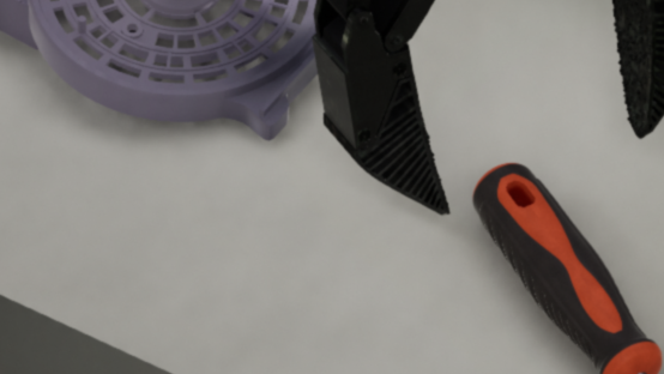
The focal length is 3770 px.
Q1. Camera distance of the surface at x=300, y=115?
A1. Depth: 4.6 ft.

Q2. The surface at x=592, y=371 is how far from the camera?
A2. I'd estimate 4.3 ft.

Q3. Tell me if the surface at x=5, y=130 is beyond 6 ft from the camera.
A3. nope

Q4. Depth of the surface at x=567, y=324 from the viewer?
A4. 4.3 ft, roughly.

